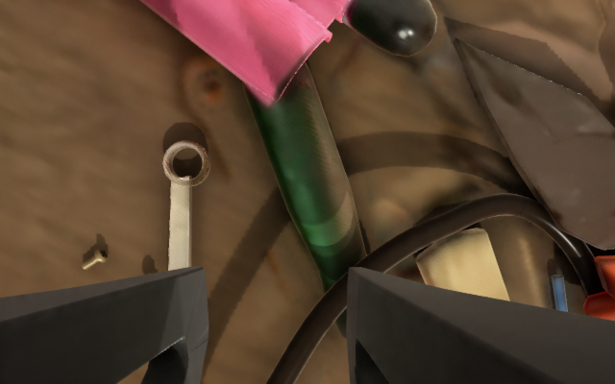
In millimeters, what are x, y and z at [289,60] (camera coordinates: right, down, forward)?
(-4, -33, 115)

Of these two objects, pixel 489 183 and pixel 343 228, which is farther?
pixel 489 183

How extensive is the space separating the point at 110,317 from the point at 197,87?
106mm

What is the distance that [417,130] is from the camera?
144mm

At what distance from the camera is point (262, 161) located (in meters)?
0.142

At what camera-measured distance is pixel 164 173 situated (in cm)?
14.0

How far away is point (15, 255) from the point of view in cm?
13.8

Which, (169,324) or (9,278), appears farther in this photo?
(9,278)

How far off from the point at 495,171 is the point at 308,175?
64 millimetres

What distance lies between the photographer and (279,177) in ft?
0.418

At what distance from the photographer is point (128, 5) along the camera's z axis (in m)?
0.139

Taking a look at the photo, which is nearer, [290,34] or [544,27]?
[290,34]

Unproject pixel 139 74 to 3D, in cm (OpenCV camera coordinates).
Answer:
(-5.1, -3.6, 14.0)

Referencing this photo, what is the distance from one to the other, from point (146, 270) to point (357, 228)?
0.066 metres

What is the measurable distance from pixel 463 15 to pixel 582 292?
0.097 m

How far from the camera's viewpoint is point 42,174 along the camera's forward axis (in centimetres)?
13.9

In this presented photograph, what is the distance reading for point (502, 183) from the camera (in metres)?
0.146
